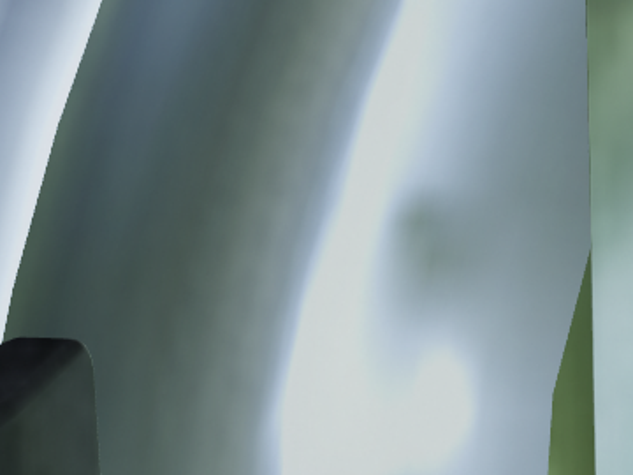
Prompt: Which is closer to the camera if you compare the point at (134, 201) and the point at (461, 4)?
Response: The point at (134, 201)

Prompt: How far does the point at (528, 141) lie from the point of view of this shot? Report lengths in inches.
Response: 7.4 in

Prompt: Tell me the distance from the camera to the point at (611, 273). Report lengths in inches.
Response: 6.0 in

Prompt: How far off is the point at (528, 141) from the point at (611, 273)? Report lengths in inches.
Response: 1.5 in

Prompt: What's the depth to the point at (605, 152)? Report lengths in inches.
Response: 5.9 in

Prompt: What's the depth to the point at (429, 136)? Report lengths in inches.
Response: 7.2 in

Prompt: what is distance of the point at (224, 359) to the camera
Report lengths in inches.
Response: 5.8 in

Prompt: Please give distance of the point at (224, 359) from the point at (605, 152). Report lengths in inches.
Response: 1.3 in

